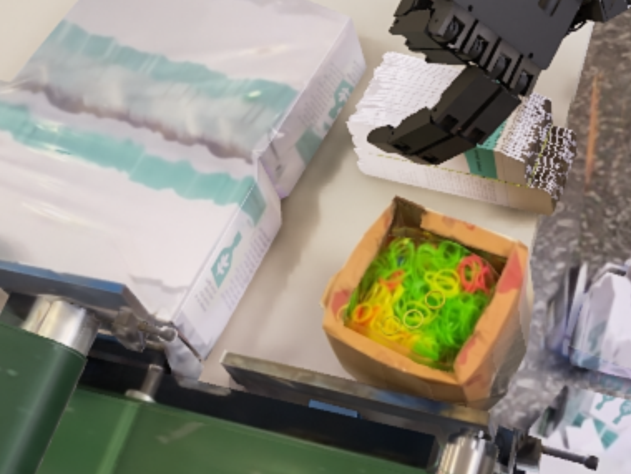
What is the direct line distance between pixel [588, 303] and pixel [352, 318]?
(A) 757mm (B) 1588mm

A

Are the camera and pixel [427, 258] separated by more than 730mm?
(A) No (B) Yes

B

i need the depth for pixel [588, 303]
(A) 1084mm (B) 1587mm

B

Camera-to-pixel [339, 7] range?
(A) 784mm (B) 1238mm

B

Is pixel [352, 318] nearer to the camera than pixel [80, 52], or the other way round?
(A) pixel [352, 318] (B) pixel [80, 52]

A

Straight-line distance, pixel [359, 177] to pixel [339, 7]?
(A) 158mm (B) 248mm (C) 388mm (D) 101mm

B

